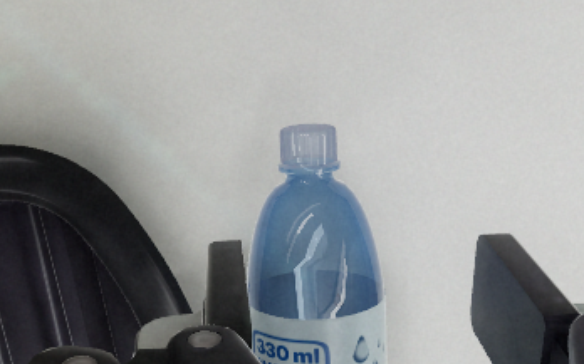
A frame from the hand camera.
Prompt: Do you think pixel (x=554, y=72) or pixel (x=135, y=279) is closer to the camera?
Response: pixel (x=135, y=279)

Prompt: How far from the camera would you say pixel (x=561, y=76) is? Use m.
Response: approximately 0.231 m

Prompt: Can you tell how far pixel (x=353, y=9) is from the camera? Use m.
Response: approximately 0.222 m

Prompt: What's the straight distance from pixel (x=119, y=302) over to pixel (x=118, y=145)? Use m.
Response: approximately 0.043 m

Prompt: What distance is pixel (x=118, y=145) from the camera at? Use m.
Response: approximately 0.223 m

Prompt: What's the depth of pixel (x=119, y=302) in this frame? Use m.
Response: approximately 0.210 m

